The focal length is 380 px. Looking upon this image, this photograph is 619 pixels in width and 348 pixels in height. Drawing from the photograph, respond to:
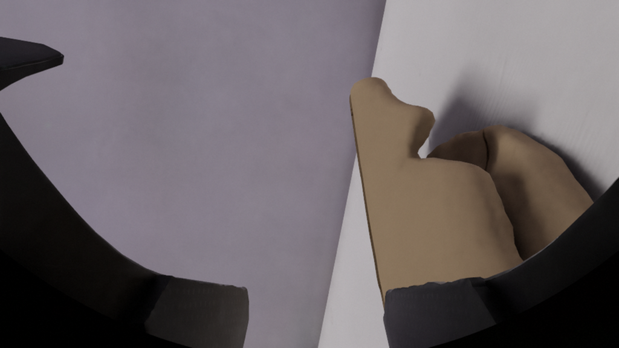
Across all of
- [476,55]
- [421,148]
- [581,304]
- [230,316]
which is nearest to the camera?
[581,304]

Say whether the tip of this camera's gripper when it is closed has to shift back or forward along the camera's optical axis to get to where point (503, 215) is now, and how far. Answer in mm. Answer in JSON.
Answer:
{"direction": "forward", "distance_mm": 81}

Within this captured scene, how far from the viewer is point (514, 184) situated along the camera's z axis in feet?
0.719

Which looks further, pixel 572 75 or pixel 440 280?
pixel 572 75

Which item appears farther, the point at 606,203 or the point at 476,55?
the point at 476,55

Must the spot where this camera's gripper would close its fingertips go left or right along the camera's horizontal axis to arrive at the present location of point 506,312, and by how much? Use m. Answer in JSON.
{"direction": "right", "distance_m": 0.025}

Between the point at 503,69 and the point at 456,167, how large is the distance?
0.116 meters

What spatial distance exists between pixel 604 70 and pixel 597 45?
0.052ft

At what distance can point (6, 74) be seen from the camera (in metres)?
0.159

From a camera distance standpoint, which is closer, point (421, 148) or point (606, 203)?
point (606, 203)

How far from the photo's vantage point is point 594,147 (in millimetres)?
204

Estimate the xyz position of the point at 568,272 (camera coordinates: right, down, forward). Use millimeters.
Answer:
(27, 10, 40)

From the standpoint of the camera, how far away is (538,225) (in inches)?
7.68

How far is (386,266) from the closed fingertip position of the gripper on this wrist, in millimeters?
141

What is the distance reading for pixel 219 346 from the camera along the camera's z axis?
0.274 feet

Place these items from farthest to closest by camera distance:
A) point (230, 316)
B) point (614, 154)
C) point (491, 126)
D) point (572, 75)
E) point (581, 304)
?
1. point (491, 126)
2. point (572, 75)
3. point (614, 154)
4. point (230, 316)
5. point (581, 304)

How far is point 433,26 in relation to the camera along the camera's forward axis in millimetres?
404

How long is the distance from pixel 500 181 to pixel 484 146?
47 mm

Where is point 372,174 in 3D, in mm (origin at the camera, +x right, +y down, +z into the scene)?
(46, 0, 282)

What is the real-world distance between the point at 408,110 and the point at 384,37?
0.336 meters

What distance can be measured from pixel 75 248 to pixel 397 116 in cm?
25.3

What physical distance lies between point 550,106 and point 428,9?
22.8 cm

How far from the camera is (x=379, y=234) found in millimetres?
258

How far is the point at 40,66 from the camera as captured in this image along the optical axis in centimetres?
17.5

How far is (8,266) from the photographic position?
0.014 m

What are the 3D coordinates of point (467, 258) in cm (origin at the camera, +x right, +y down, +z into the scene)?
(7.9, 4.2, 19.1)

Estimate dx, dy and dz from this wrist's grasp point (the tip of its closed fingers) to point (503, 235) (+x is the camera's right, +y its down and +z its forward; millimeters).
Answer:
(94, -2, 75)
